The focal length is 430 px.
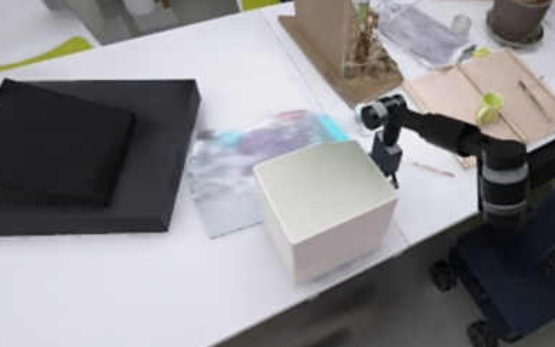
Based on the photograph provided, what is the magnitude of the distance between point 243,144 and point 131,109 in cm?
35.7

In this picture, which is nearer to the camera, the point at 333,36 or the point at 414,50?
the point at 333,36

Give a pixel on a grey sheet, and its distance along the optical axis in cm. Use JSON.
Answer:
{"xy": [433, 47], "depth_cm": 175.8}

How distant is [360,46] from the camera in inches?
63.72

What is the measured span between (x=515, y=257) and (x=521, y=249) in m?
0.072

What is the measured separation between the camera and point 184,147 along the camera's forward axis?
1484 millimetres

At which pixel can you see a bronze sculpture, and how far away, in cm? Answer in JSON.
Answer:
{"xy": [331, 56], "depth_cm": 163.8}

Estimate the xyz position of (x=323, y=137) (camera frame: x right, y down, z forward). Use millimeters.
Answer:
(166, -123, 1509)

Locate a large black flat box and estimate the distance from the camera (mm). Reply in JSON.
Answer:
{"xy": [173, 133], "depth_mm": 1445}

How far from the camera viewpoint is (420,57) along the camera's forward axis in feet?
5.648

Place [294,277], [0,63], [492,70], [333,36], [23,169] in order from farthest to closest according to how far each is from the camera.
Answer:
[0,63]
[492,70]
[333,36]
[23,169]
[294,277]

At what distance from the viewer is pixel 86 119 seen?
1.406 meters

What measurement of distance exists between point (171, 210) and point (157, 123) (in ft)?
0.945

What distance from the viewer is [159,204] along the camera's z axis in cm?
129.7

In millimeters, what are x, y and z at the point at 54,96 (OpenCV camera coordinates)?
(-627, -219, 1435)

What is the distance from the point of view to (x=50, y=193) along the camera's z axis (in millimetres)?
1261

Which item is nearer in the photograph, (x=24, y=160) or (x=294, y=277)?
(x=294, y=277)

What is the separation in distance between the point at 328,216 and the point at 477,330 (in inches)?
43.56

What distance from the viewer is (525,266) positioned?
161.4 cm

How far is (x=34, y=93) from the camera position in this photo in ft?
4.693
